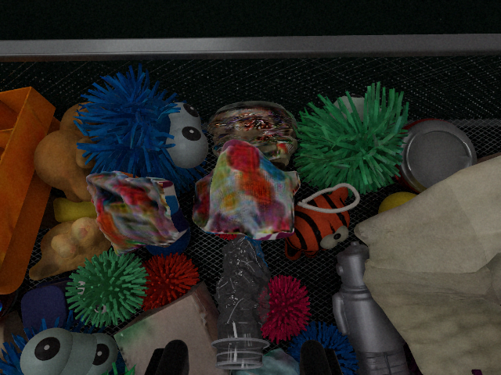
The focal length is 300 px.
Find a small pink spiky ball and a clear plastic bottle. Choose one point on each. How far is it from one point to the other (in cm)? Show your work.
Small pink spiky ball: pixel (283, 296), depth ≈ 18.0 cm
Clear plastic bottle: pixel (243, 298), depth ≈ 15.9 cm
Gap in the image plane ≈ 2.5 cm
Depth gap = 18.0 − 15.9 = 2.1 cm
Distance = √(gap in the image plane² + depth gap²) = √(2.5² + 2.1²) = 3.3 cm
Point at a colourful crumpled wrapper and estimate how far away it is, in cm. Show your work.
Position in the image: (143, 220)
Edge pixels: (96, 219), (176, 197)
Apparent size = √((176 − 96)² + (219 − 197)²) = 83 px
Actual size ≈ 4.2 cm
Depth = focal length × actual size ÷ apparent size = 300 × 4.2 ÷ 83 = 15.2 cm
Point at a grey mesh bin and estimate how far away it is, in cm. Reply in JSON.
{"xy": [232, 44], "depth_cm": 16.6}
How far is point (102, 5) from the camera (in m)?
0.25
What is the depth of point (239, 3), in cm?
25.2
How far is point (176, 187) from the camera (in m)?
0.20
